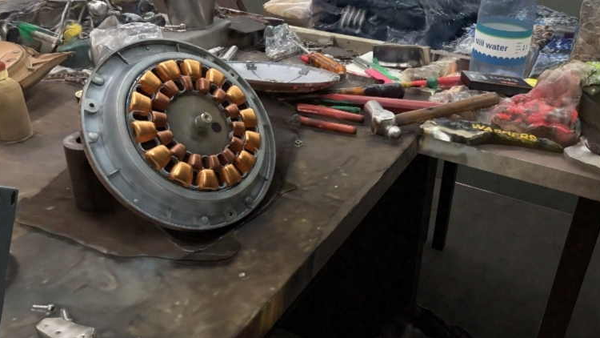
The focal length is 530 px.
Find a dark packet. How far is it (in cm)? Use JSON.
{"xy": [458, 127], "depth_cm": 71.8}
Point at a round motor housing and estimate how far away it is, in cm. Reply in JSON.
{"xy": [214, 150], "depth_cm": 54.1}
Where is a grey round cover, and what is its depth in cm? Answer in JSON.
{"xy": [324, 78], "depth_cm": 86.9}
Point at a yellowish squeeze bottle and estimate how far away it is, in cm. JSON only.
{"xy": [2, 125], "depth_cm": 63.5}
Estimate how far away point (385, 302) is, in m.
1.229
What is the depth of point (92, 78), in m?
0.495
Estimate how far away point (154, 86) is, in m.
0.506
